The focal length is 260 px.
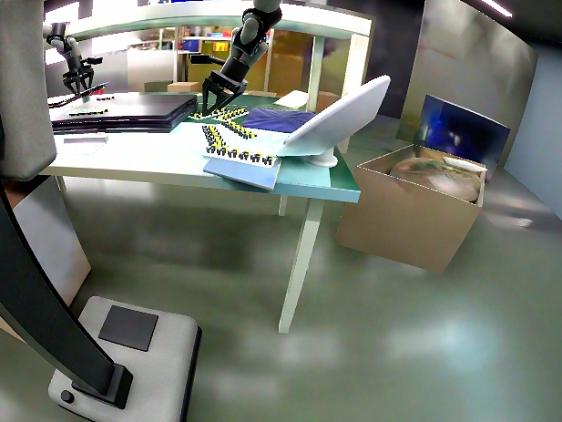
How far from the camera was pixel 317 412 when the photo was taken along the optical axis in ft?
2.48

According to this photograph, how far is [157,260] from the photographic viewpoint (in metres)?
1.27

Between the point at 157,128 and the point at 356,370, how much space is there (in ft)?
3.88

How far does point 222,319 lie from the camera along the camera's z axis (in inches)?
41.50

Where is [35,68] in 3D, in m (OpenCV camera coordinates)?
(-0.347, -0.202, 0.210)

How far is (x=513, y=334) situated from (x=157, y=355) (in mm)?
1875

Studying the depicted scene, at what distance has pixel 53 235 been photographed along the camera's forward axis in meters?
0.81

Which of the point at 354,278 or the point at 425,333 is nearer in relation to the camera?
the point at 425,333

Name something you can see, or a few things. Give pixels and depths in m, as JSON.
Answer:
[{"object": "dark rectangular slab", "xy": [180, 117], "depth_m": 0.816}, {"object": "circuit board panel", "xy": [219, 152], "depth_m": 0.611}, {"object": "white slanted disc", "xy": [342, 117], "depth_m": 0.474}]

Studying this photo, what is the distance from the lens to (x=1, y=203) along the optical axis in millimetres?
217

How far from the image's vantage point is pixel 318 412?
0.76 m

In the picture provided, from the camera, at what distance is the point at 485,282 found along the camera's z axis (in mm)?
1379

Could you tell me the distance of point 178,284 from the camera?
1166mm

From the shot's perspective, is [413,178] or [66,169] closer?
[66,169]

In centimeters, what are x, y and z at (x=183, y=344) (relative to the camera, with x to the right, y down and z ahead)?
(-32.0, 44.3, 73.8)

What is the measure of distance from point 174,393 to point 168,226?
1079mm

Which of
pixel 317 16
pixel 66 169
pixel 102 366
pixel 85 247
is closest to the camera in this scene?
pixel 102 366

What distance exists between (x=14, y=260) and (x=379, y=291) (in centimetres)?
144.7
